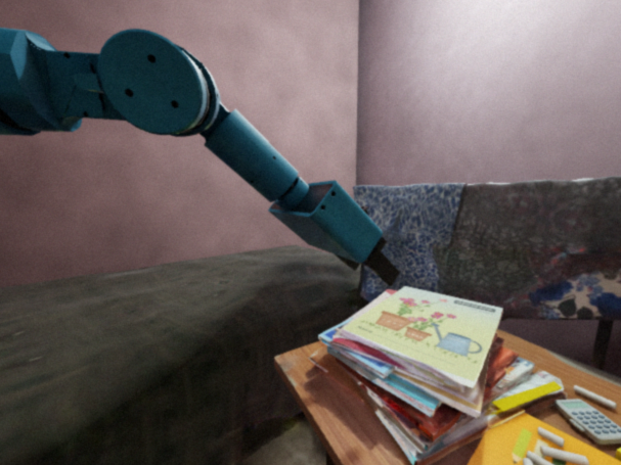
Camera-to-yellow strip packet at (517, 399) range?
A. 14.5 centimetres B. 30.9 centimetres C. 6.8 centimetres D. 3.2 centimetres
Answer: B. 30.9 centimetres
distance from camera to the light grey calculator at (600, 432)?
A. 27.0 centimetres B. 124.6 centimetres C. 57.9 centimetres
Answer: A. 27.0 centimetres
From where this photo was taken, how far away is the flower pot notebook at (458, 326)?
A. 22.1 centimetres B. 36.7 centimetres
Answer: B. 36.7 centimetres
